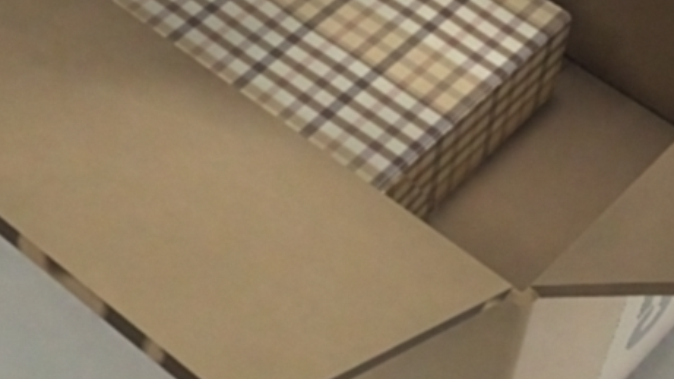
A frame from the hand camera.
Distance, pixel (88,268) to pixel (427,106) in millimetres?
It's about 168 millimeters.
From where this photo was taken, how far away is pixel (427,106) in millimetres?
Estimated at 367 millimeters.
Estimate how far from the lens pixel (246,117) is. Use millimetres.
About 273 millimeters from the camera.
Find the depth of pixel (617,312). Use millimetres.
313 millimeters.
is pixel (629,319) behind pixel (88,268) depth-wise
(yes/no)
Yes.
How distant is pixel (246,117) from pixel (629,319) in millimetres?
103 millimeters or so.
